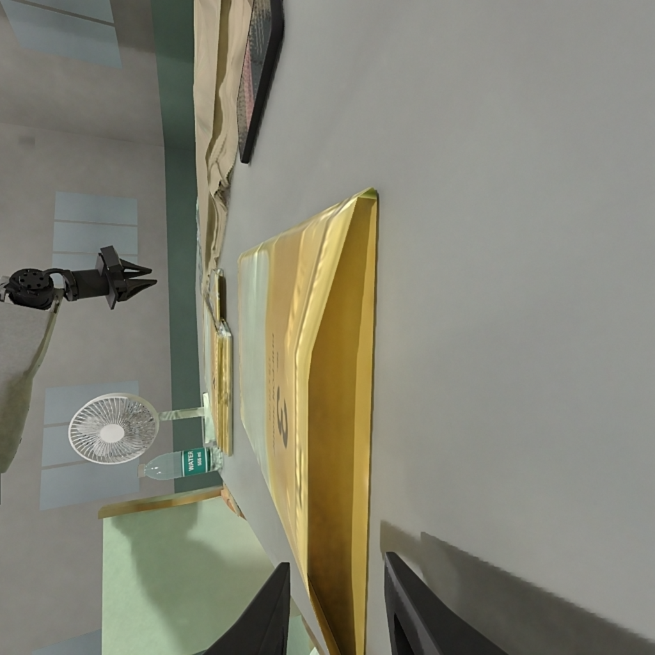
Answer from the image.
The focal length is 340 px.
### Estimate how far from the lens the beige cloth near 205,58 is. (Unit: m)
The beige cloth near 205,58 sits about 0.483 metres away.

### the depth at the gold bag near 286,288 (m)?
It's roughly 0.211 metres from the lens.

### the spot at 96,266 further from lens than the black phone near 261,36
yes

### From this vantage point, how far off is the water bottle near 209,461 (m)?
Approximately 0.868 metres.

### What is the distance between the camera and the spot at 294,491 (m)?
About 0.172 metres from the camera.

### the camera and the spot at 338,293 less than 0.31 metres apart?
yes

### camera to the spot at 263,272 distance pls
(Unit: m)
That's 0.293 metres.

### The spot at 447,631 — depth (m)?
Roughly 0.063 metres from the viewpoint.

